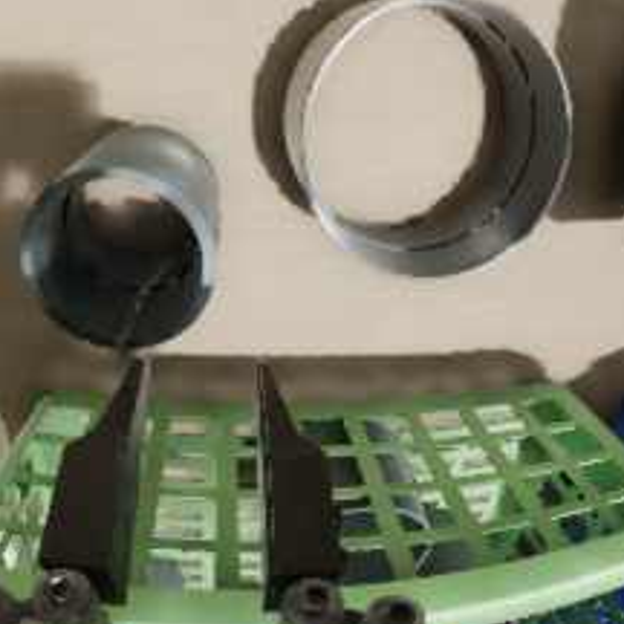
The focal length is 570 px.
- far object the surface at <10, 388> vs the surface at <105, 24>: the surface at <10, 388>
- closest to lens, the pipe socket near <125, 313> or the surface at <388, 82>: the pipe socket near <125, 313>
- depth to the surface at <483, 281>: 268 millimeters
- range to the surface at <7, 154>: 207 millimeters
